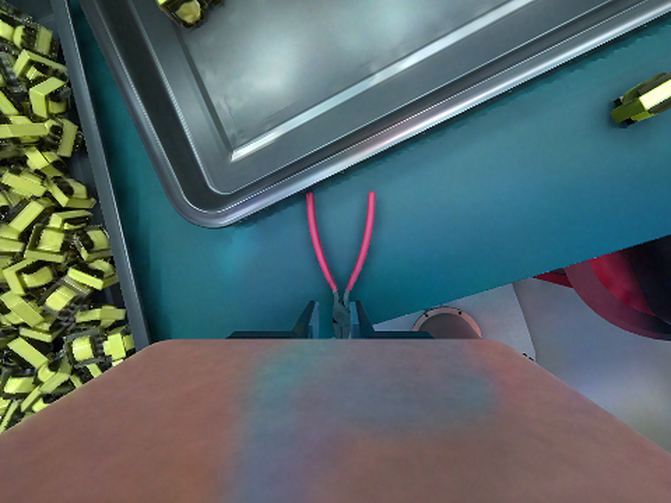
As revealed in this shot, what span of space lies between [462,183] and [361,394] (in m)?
0.165

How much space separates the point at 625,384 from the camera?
2.720ft

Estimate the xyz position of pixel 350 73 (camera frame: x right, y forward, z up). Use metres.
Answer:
(0.010, 0.190, 0.120)

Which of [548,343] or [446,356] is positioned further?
[548,343]

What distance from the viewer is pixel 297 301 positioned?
217mm

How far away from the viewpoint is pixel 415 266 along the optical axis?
7.80 inches

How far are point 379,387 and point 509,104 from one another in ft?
0.639

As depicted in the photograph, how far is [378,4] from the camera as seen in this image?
183 millimetres

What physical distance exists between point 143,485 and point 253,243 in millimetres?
183

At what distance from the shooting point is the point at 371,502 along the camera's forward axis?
3.9 centimetres

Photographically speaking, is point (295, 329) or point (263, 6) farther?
point (263, 6)

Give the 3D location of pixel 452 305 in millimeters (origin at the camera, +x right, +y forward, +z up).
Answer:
(365, 875, -167)

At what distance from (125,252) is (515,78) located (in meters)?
0.278

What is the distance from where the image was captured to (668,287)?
35.8cm

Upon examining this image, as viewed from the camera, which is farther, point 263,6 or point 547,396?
point 263,6

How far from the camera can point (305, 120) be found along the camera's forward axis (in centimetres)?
20.0

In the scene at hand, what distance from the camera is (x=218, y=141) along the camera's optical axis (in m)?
0.213
